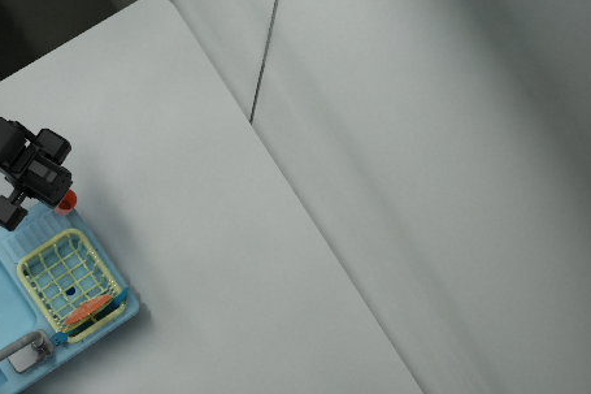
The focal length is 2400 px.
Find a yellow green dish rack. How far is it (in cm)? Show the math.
Position in the image: (117, 310)
Opposite edges: (43, 243), (100, 328)
Size in pixels = √((100 - 43)² + (328 - 243)²) = 102 px
Real size ≈ 18.5 cm
Depth = focal length × real size / size in pixels = 2400 × 18.5 / 102 = 435.3 cm
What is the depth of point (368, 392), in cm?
441.9
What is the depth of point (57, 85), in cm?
453.1
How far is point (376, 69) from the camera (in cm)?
343.3
